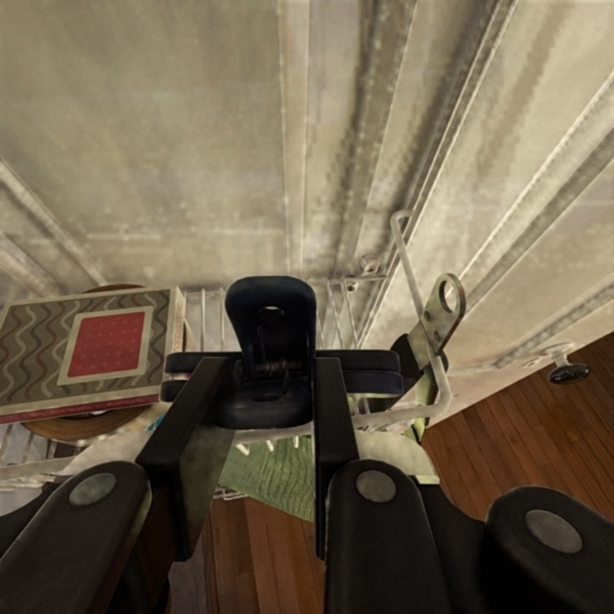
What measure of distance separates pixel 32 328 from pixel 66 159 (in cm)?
9.0

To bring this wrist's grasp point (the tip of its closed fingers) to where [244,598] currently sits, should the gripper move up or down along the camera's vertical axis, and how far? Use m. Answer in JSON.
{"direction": "down", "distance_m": 0.850}

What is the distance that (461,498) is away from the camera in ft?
3.613

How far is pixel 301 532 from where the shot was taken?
103.7 cm

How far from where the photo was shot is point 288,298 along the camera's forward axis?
0.251 ft

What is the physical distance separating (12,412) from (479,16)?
0.838ft

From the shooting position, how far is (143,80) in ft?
0.400

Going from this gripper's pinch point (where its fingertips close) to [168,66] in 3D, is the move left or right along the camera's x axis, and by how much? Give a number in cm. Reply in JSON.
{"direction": "left", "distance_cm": 4.3}

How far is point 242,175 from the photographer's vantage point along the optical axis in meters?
0.163

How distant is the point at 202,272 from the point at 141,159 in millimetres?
88

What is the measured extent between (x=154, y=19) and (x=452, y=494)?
4.493ft

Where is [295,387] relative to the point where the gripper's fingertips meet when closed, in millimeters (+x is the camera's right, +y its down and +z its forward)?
(6, 1, 6)

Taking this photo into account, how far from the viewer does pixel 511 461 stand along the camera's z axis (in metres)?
1.168

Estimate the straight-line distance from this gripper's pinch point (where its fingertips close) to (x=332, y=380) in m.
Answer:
0.023

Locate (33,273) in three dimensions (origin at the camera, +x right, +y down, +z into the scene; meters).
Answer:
(-0.176, -0.022, 0.205)

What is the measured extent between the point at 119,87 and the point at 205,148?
3.8cm

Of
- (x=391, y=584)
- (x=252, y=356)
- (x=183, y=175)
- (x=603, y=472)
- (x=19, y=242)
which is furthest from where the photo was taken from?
(x=603, y=472)

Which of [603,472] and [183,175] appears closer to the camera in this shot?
[183,175]

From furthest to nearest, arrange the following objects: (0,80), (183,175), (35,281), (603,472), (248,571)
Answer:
(603,472) → (248,571) → (35,281) → (183,175) → (0,80)

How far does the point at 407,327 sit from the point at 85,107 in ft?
1.037

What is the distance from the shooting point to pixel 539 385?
1.324 metres

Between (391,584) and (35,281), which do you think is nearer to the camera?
(391,584)

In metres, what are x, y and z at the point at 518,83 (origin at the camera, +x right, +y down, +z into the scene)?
(0.094, -0.099, 0.140)

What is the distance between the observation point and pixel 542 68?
0.136 m

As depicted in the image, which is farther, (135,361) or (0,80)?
(135,361)

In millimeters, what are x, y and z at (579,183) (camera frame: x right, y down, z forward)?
(176, -80, 205)

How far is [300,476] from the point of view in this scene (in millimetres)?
331
